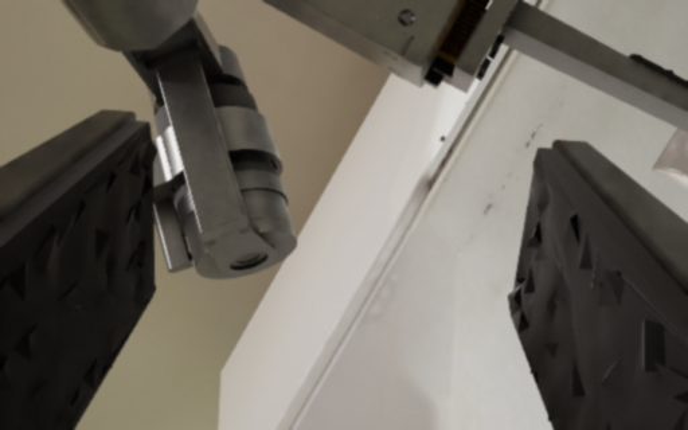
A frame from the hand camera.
From this vantage point, how far off is the spot at pixel [685, 63], in m? It's roughly 1.22 meters from the lens.
How far is the spot at pixel [622, 43] from me, looking through this camera, in m? Estimated at 1.20 meters.
Need the closer of the spot at pixel [582, 375] and the spot at pixel [217, 234] to the camera. The spot at pixel [582, 375], by the look of it.
Please compute the straight-line distance between the spot at pixel [511, 341] and the spot at pixel [582, 375]. [m] 1.25 meters or so.
how far away is the spot at pixel [403, 380] from the camera in this shot
[m] Its depth is about 1.26 meters.
Can you estimate how far the spot at pixel [217, 234] is from the spot at pixel [403, 380], in m? Somewhere around 0.89 meters.
how far away is the spot at pixel [668, 202] from the camera in this shot
[m] Depth: 1.26 meters.
Give the depth of the spot at pixel [511, 341] relative to the camera. [m] 1.27 meters or so.
